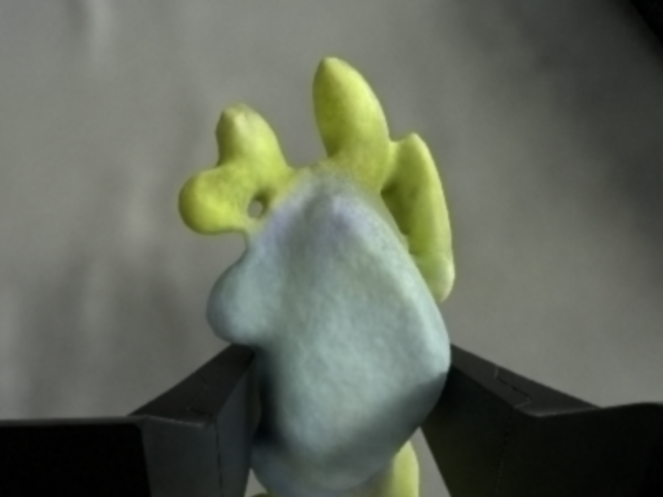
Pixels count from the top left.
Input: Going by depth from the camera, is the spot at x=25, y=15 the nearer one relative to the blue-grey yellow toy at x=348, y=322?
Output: nope
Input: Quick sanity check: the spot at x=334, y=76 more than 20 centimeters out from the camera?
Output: nope
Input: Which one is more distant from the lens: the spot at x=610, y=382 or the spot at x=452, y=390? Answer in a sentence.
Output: It would be the spot at x=610, y=382.
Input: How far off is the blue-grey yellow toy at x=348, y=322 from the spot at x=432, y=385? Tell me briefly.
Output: approx 2.5 centimeters
